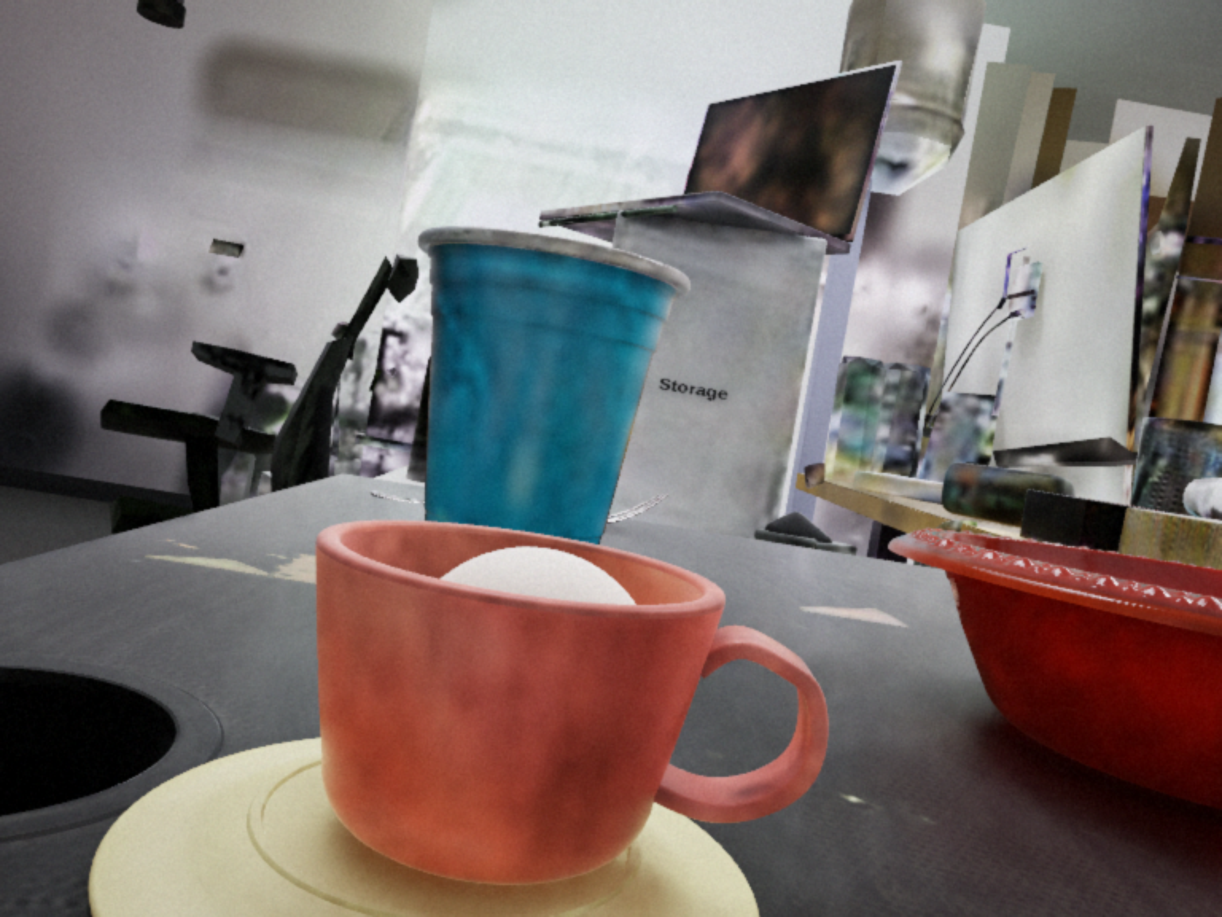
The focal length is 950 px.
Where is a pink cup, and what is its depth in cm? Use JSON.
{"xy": [586, 693], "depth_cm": 11.5}
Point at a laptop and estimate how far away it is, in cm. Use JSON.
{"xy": [754, 179], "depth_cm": 140.4}
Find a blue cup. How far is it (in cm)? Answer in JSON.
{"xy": [532, 363], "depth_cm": 30.4}
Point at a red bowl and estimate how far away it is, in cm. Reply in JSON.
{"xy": [1109, 672], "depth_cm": 23.0}
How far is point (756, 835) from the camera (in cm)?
17.4
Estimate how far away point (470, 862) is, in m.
0.118
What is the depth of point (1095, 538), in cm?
73.9
